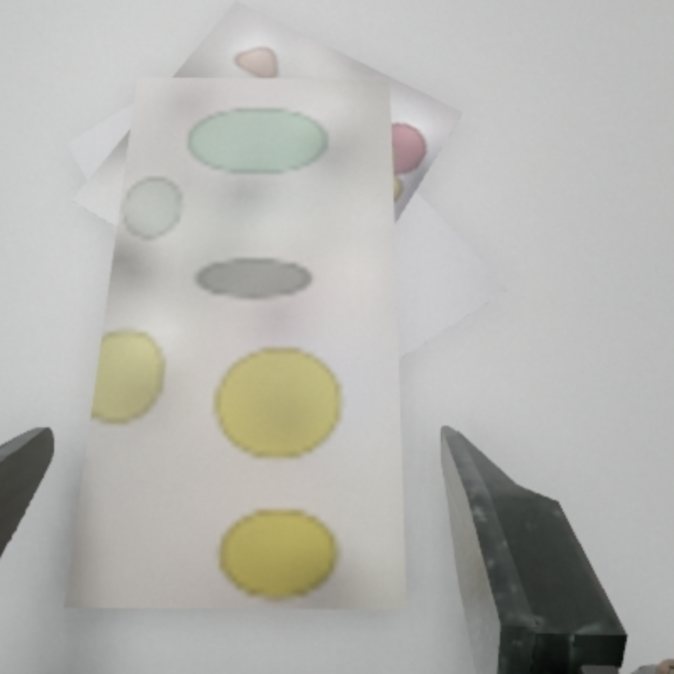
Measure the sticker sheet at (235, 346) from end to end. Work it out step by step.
Physical size ≈ 13.2 cm
Opposite edges: (235, 77), (235, 607)
Size in pixels = 607 - 77 = 530 px
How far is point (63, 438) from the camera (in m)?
0.15
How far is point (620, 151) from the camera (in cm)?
17.9
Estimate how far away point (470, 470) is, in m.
0.11
